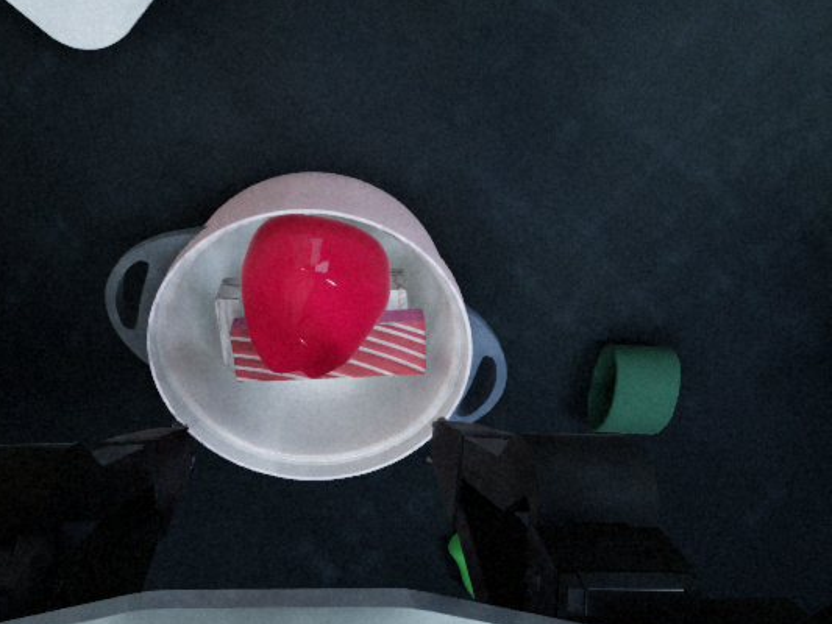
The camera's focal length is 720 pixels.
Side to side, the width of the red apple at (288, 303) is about 2.0 inches.
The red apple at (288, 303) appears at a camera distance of 9.1 inches.
